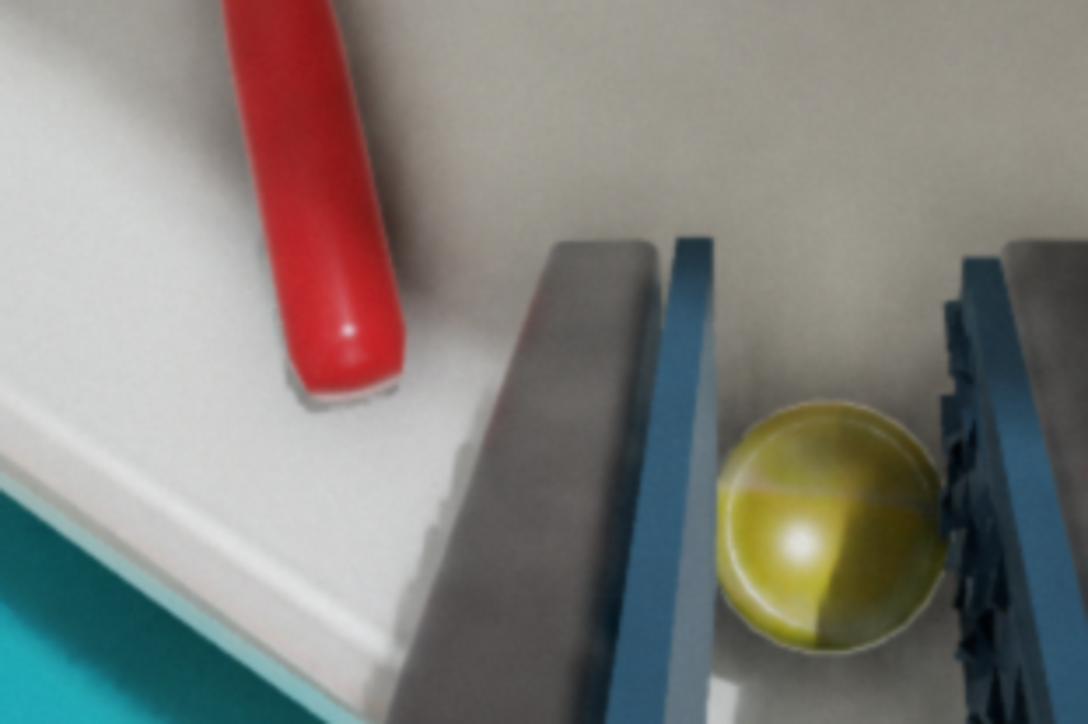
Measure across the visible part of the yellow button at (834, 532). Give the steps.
True span ≈ 1.4 cm
Opposite edges: (834, 402), (834, 653)
Span in the image = 653 − 402 = 251 px
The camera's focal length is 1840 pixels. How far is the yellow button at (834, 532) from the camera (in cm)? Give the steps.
Depth = focal length × true span ÷ span in the image = 1840 × 1.4 ÷ 251 = 10.3 cm
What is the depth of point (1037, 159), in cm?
13.2
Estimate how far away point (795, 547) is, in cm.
10.6
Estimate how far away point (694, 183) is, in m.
0.13
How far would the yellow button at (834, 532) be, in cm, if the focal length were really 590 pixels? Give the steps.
Depth = focal length × true span ÷ span in the image = 590 × 1.4 ÷ 251 = 3.3 cm
